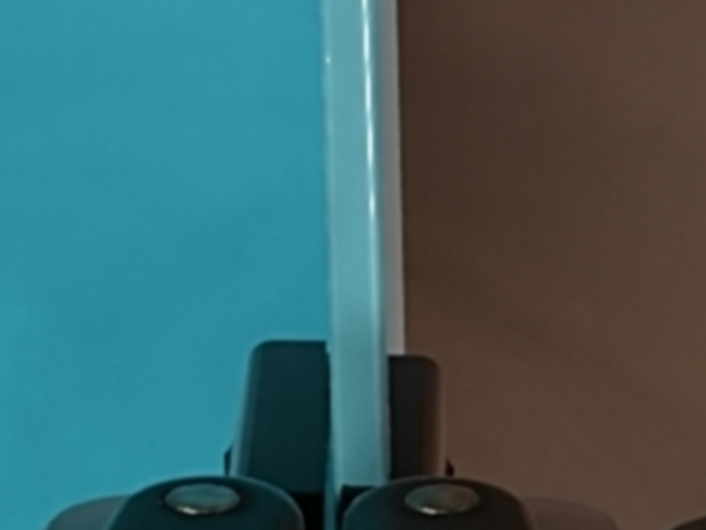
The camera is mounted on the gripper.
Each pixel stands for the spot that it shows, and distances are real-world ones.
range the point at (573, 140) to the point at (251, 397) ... 12.0 centimetres.
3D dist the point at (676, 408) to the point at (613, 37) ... 4.9 centimetres.
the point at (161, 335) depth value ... 24.8 centimetres.
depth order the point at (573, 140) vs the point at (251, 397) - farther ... The point at (573, 140).
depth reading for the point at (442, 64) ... 27.7 centimetres.
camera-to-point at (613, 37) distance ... 27.2 centimetres.
